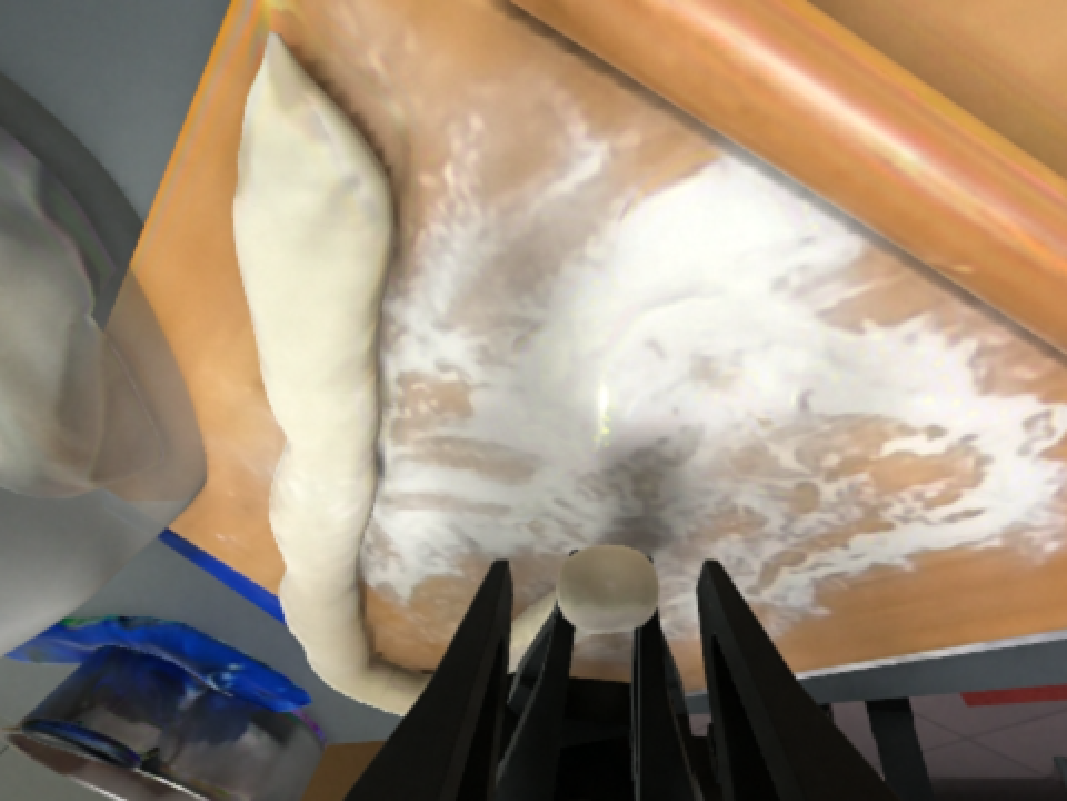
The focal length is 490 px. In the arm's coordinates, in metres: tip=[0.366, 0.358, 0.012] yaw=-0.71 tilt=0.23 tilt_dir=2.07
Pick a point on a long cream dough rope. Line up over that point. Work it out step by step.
Long cream dough rope: pixel (332, 219)
Where the gripper would land: (640, 404)
Gap right in the picture ≈ -0.082 m
Gap up in the picture ≈ 0.065 m
Picture right, in the arm's axes = (cos(yaw), sin(yaw)) = (cos(-0.71), sin(-0.71)) = (0.758, -0.652)
Picture up, in the arm's axes = (-sin(yaw), cos(yaw)) = (0.652, 0.758)
Move = gap right × picture right + gap up × picture up = -0.082 × (0.758, -0.652) + 0.065 × (0.652, 0.758) = (-0.020, 0.103) m
Goal = tip + move = (0.366, 0.358) + (-0.020, 0.103) = (0.346, 0.461) m
Distance to move = √((-0.020)² + 0.103²) = 0.105 m
Lined up before moving (within 0.02 m)? 0.105 ≥ 0.02, so no
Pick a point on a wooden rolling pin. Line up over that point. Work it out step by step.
Wooden rolling pin: pixel (861, 103)
Where the gripper would land: (640, 404)
Gap right in the picture ≈ 0.037 m
Gap up in the picture ≈ 0.094 m
Picture right, in the arm's axes = (cos(yaw), sin(yaw)) = (cos(-0.71), sin(-0.71)) = (0.758, -0.652)
Picture up, in the arm's axes = (-sin(yaw), cos(yaw)) = (0.652, 0.758)
Move = gap right × picture right + gap up × picture up = 0.037 × (0.758, -0.652) + 0.094 × (0.652, 0.758) = (0.089, 0.047) m
Goal = tip + move = (0.366, 0.358) + (0.089, 0.047) = (0.455, 0.405) m
Distance to move = √(0.089² + 0.047²) = 0.101 m
Lined up before moving (within 0.02 m)? 0.101 ≥ 0.02, so no
